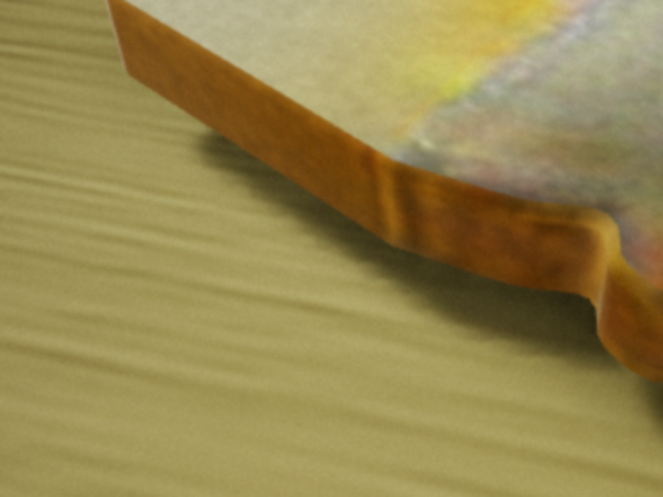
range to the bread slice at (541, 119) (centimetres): 12.3
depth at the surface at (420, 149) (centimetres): 12.1
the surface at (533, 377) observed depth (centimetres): 13.4
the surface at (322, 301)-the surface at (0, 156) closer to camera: surface at (322, 301)
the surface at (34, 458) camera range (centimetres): 13.2
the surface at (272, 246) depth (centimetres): 15.4
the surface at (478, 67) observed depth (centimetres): 13.1
